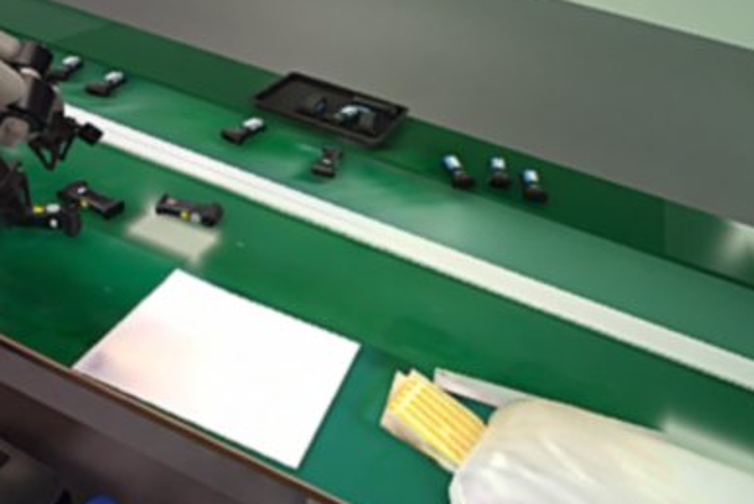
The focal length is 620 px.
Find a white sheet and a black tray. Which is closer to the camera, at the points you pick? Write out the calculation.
White sheet: at (224, 351), depth ~ 120.1 cm
Black tray: at (284, 94), depth ~ 223.5 cm
Depths: 120.1 < 223.5
Answer: white sheet
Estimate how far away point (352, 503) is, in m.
0.993
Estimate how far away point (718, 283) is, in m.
1.736
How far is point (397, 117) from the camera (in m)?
2.167
